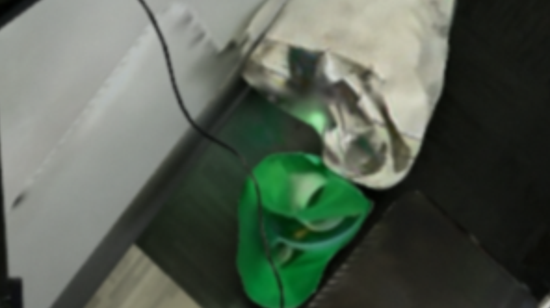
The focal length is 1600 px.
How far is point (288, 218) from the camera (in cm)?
265.5
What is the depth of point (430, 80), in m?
2.564
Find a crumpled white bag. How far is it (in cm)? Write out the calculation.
Position in the image: (352, 49)
Opposite edges: (288, 2), (434, 104)
Size in the image = √((434 - 288)² + (104 - 2)²) = 178 px
Real size ≈ 29.6 cm
Depth = focal length · real size / size in the image = 1600 · 29.6 / 178 = 266.1 cm
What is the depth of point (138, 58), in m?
2.373
